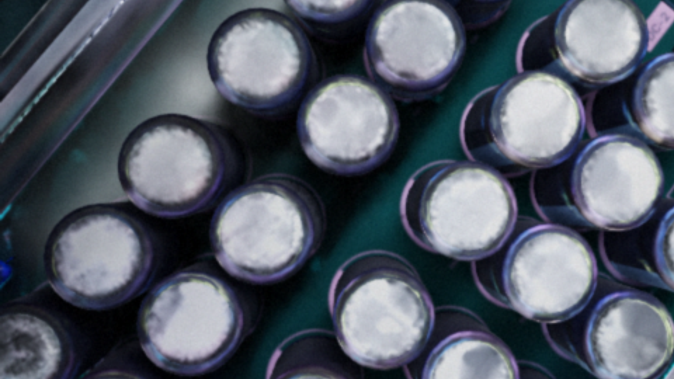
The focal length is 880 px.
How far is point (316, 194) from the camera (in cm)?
36.3
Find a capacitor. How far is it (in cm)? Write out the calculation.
Pixel: (601, 166)
Opposite edges: (598, 136), (598, 229)
Span in pixels = 229 - 136 = 93 px
Actual span ≈ 3.3 cm
Depth = focal length * actual span / span in pixels = 880 * 3.3 / 93 = 31.2 cm
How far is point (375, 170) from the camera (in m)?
0.366
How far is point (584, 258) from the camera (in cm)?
31.2
